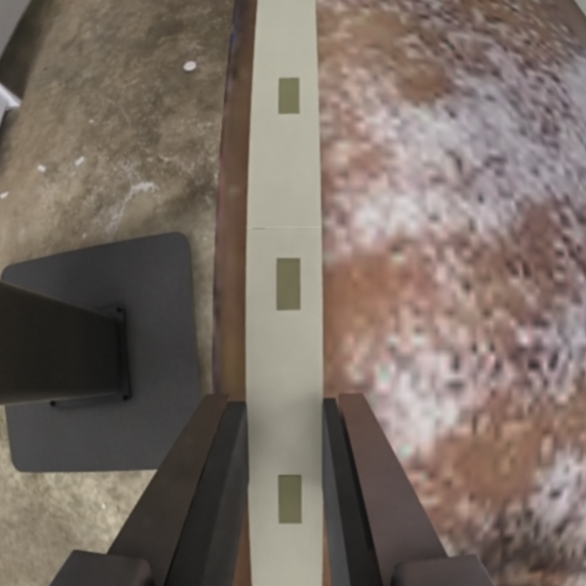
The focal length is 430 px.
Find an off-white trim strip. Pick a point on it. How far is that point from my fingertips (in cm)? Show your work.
Where the fingertips would meet: pixel (284, 437), depth ≈ 7.2 cm
Off-white trim strip: pixel (275, 500), depth ≈ 7.1 cm
Forward = object depth − fingertip depth = 7.1 − 7.2 = -0.1 cm
Right of the fingertips ≈ -0.2 cm
Down from the fingertips ≈ 1.1 cm
Distance = √(forward² + right² + down²) = √((-0.1)² + (-0.2)² + 1.1²) = 1.1 cm
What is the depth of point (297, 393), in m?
0.071
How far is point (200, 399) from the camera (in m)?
0.819
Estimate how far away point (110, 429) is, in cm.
81.3
